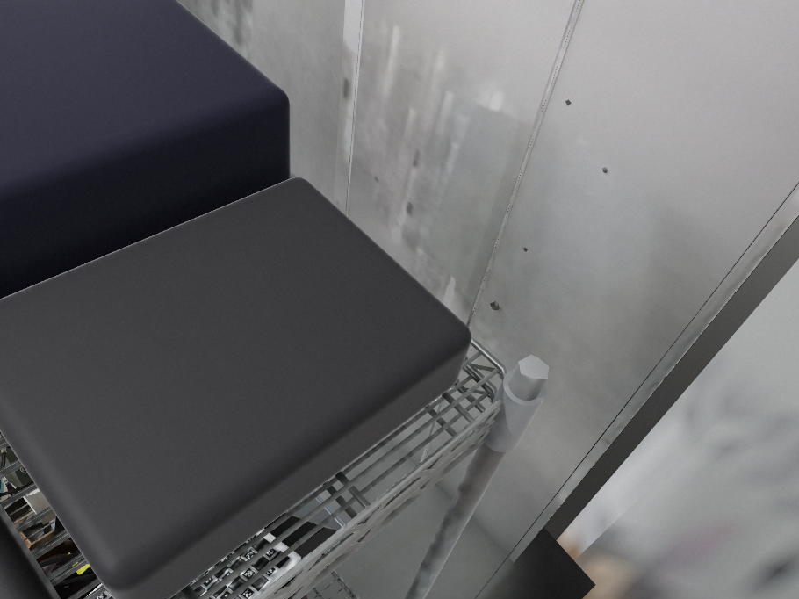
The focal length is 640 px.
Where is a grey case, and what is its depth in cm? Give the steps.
Position in the image: (324, 357)
Endpoints: (36, 485), (369, 236)
Size in the image = sqrt((369 - 36)**2 + (485 - 236)**2) = 416 px
Real size ~ 25.3 cm
Depth = focal length * real size / size in the image = 640 * 25.3 / 416 = 38.9 cm
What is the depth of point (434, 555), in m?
0.76
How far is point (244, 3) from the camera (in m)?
1.51
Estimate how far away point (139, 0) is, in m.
0.51
